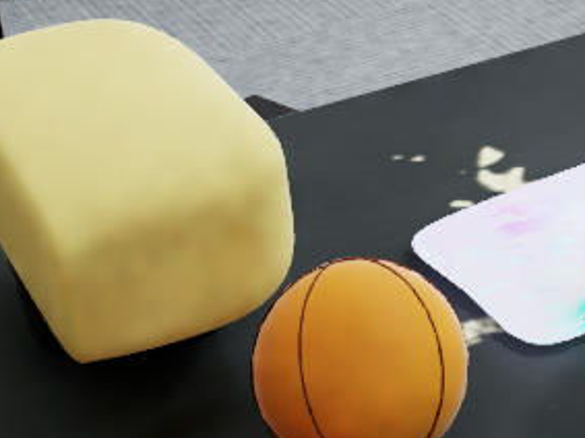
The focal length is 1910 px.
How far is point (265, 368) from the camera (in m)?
0.509
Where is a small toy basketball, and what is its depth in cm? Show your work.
Location: (377, 401)
Opposite edges: (264, 318), (456, 414)
Span in pixels = sqrt((456 - 264)^2 + (414 - 318)^2) = 215 px
True span ≈ 5.8 cm
Distance from the camera = focal length * true span / span in pixels = 1910 * 5.8 / 215 = 51.5 cm
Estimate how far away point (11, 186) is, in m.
0.546
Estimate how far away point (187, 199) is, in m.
0.526
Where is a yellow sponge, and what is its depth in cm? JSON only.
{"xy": [201, 240], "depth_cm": 53.1}
